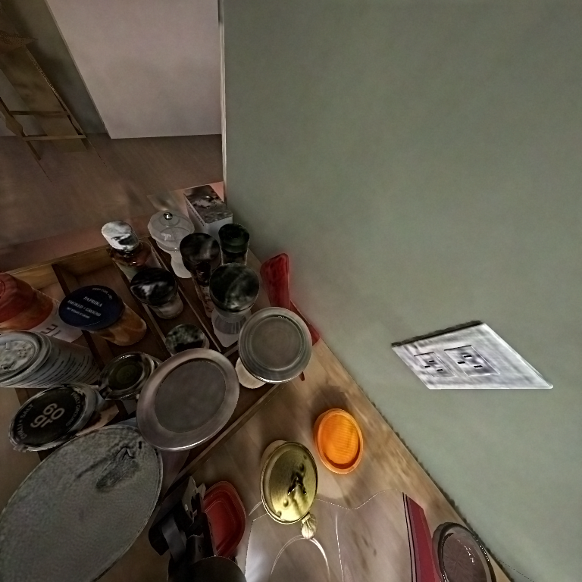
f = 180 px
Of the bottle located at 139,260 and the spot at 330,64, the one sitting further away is the bottle located at 139,260.
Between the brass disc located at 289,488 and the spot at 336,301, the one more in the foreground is the brass disc located at 289,488.
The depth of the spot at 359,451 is 28.3 cm.
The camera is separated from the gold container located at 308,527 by 21.1 cm.
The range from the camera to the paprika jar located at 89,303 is 20.5 cm.
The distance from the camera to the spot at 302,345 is 15.9 cm.
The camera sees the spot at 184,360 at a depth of 13.6 cm.
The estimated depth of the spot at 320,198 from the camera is 23.2 cm.
